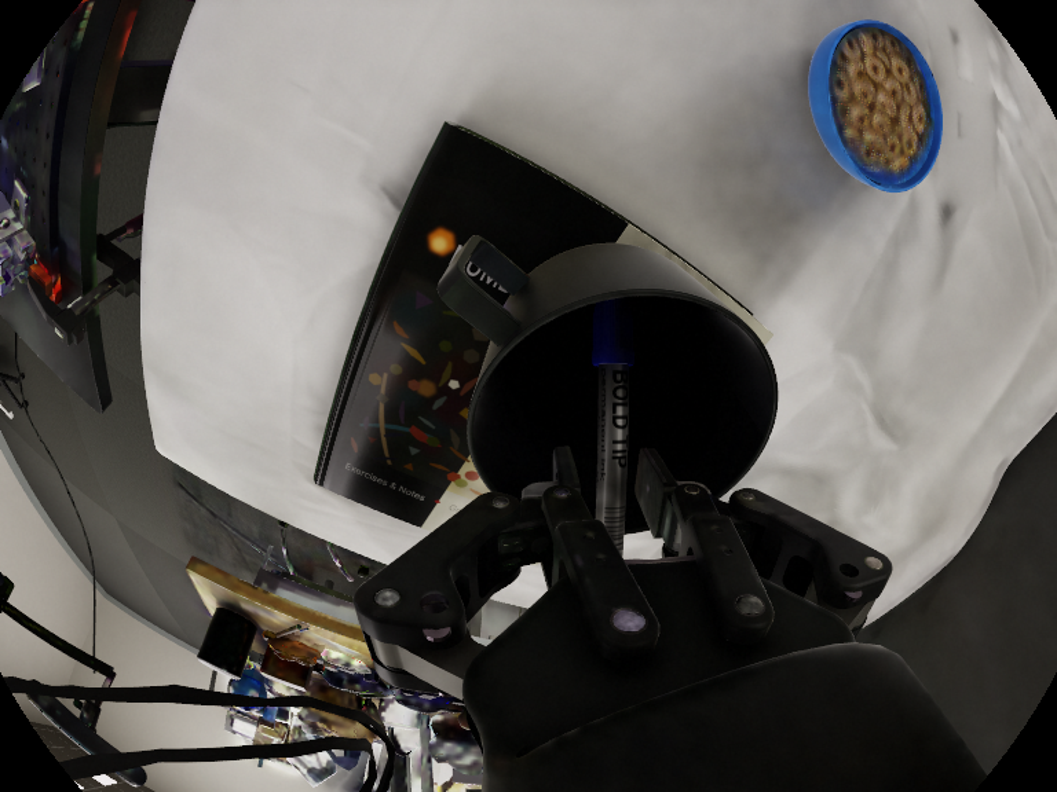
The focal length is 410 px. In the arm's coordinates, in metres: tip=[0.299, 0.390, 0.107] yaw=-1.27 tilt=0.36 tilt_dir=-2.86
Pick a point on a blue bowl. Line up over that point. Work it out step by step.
Blue bowl: pixel (867, 107)
Where the gripper would land: (584, 368)
Gap right in the picture: about 0.143 m
Gap up in the picture: about 0.173 m
Picture right, in the arm's axes = (cos(yaw), sin(yaw)) = (cos(-1.27), sin(-1.27)) = (0.296, -0.955)
Picture up, in the arm's axes = (-sin(yaw), cos(yaw)) = (0.955, 0.296)
Move = gap right * picture right + gap up * picture up = 0.143 * (0.296, -0.955) + 0.173 * (0.955, 0.296) = (0.208, -0.085) m
Goal = tip + move = (0.299, 0.390) + (0.208, -0.085) = (0.507, 0.305) m
Distance to move = sqrt(0.208^2 + (-0.085)^2) = 0.225 m
Already lined up (within 0.02 m)? 0.225 >= 0.02, so no
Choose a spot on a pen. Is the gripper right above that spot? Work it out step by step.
Pen: pixel (615, 359)
Where the gripper would land: (584, 368)
Gap right in the picture: about 0.007 m
Gap up in the picture: about 0.031 m
Picture right, in the arm's axes = (cos(yaw), sin(yaw)) = (cos(-1.27), sin(-1.27)) = (0.296, -0.955)
Picture up, in the arm's axes = (-sin(yaw), cos(yaw)) = (0.955, 0.296)
Move = gap right * picture right + gap up * picture up = 0.007 * (0.296, -0.955) + 0.031 * (0.955, 0.296) = (0.032, 0.002) m
Goal = tip + move = (0.299, 0.390) + (0.032, 0.002) = (0.331, 0.392) m
Distance to move = sqrt(0.032^2 + 0.002^2) = 0.032 m
Lined up (within 0.02 m)? 0.032 >= 0.02, so no
